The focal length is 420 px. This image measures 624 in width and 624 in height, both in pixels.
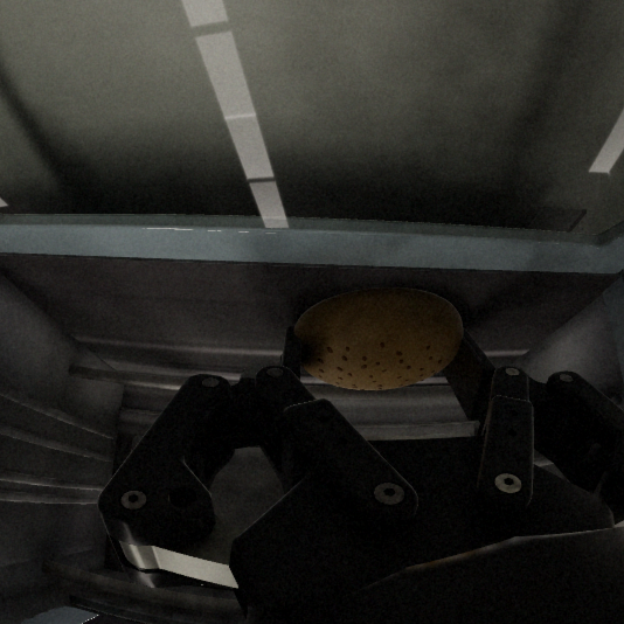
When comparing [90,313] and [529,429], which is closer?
[529,429]

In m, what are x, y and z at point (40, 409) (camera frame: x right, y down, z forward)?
(-0.126, 0.050, 0.167)

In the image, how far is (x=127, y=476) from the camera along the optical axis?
0.08 m

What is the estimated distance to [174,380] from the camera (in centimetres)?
20.2

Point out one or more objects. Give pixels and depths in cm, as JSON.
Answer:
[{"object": "toy burger bun", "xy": [360, 328], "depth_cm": 13.8}]

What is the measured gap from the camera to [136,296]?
15.2 cm

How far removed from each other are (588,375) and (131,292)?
19.0 centimetres

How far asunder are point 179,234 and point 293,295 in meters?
0.05

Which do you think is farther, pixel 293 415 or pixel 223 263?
pixel 223 263

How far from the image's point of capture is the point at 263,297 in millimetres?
149

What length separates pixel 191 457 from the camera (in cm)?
9.6

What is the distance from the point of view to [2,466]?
138 millimetres

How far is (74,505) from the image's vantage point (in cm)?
19.7

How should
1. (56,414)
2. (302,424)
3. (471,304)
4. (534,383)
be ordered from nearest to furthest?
1. (302,424)
2. (534,383)
3. (471,304)
4. (56,414)

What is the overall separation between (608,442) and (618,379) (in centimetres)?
5.2

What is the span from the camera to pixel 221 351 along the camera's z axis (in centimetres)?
20.8

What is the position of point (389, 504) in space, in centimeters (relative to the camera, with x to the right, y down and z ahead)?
(1.4, 3.6, 7.2)

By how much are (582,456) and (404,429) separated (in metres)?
0.17
